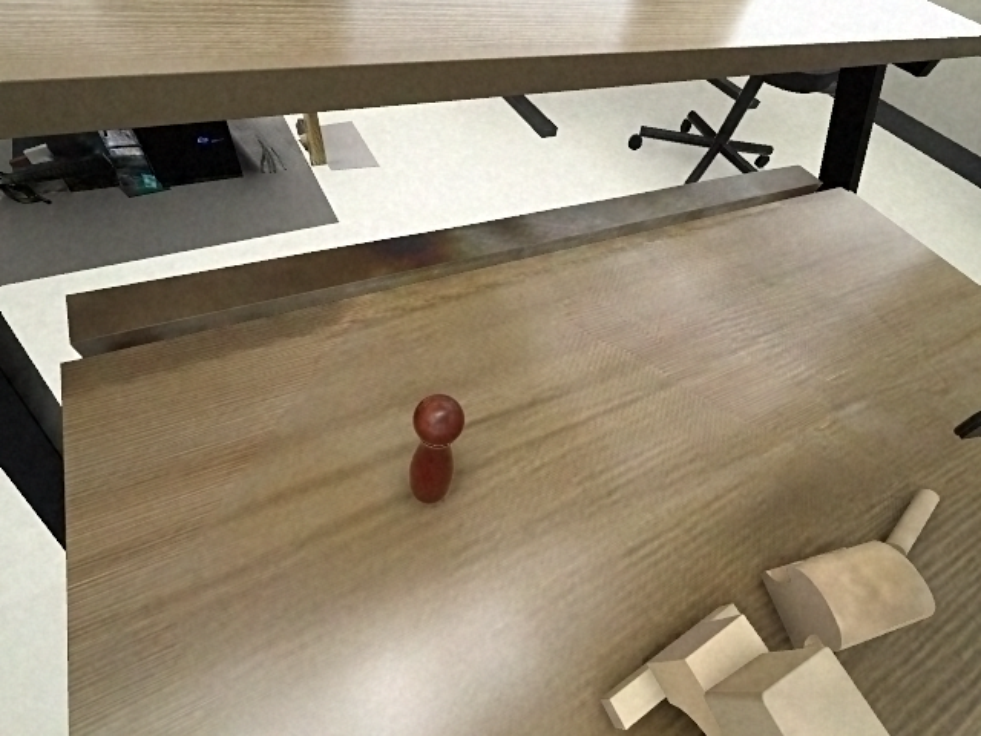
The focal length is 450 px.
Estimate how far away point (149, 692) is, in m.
0.152
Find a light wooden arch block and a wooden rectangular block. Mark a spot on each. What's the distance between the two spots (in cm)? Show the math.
Light wooden arch block: at (692, 673), depth ≈ 14.7 cm
Wooden rectangular block: at (636, 686), depth ≈ 16.6 cm
Gap in the image plane ≈ 2.1 cm
Depth gap = 16.6 − 14.7 = 1.9 cm
Straight-line distance = √(gap in the image plane² + depth gap²) = √(2.1² + 1.9²) = 2.8 cm
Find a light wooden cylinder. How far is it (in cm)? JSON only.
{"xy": [920, 508], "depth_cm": 23.3}
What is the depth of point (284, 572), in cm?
17.9
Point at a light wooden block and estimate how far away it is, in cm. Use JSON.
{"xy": [883, 597], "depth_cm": 18.0}
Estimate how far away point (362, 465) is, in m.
0.208
